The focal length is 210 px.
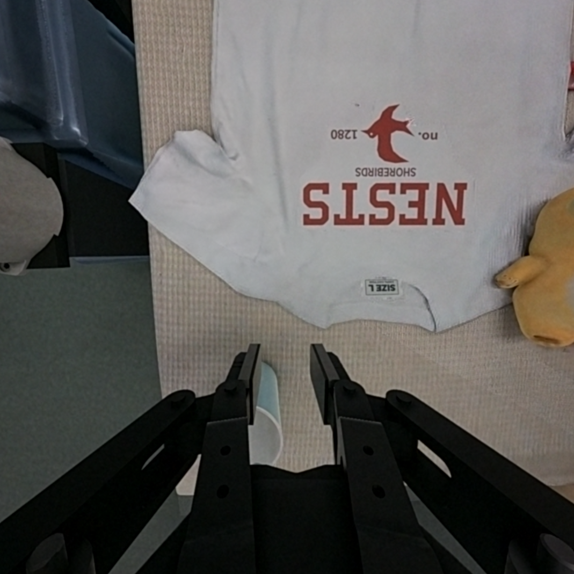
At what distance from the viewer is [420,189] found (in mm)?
294

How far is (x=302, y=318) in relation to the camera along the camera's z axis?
318mm

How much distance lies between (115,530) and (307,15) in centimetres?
47.3

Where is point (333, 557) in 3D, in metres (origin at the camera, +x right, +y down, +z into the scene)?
(0.008, 0.050, 0.044)

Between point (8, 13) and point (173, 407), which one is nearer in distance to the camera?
point (173, 407)

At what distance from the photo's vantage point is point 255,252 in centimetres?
29.6

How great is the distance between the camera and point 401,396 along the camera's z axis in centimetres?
8.3

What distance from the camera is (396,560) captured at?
1.49 inches

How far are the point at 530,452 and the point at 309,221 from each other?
517 mm

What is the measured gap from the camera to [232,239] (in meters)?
0.291

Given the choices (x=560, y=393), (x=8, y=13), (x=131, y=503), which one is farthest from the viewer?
(x=560, y=393)

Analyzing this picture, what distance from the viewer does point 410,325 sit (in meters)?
0.333

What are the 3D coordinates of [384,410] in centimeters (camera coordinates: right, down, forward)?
(3.6, 4.5, 8.5)

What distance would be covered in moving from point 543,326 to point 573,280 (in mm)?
63

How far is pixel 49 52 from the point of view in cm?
26.6

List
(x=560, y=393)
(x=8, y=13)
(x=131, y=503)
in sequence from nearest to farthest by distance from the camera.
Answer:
(x=131, y=503), (x=8, y=13), (x=560, y=393)

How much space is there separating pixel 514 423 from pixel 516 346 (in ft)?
0.419

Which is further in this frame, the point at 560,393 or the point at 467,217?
the point at 560,393

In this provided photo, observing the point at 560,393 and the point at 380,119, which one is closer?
the point at 380,119

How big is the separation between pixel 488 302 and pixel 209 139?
1.547 ft

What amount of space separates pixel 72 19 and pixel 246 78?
32.7 cm

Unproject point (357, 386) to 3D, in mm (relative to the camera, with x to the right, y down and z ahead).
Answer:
(28, 39, 90)

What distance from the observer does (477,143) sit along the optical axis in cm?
28.7
